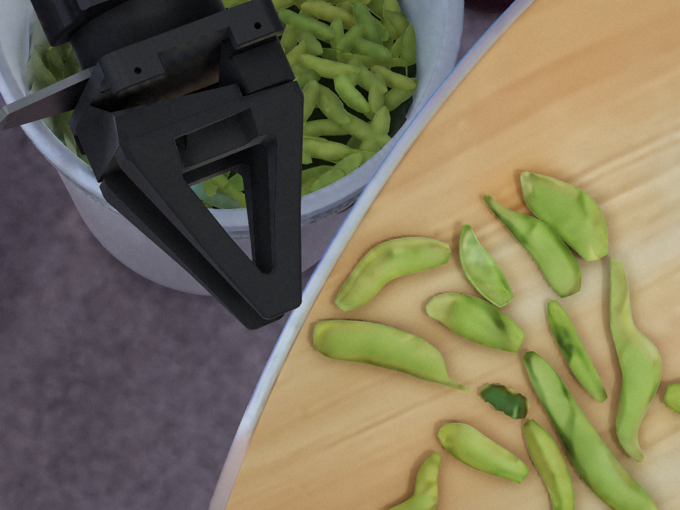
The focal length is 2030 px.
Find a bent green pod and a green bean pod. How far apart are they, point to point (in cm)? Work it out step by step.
Bent green pod: at (434, 253), depth ~ 84.2 cm
Green bean pod: at (649, 372), depth ~ 83.6 cm
Gap across the image ~ 10.1 cm
Depth gap = 84.2 - 83.6 = 0.6 cm
Distance = sqrt(gap across the image**2 + depth gap**2) = sqrt(10.1**2 + 0.6**2) = 10.1 cm
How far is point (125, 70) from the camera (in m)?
0.683
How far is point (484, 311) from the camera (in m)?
0.837
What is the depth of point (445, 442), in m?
0.827
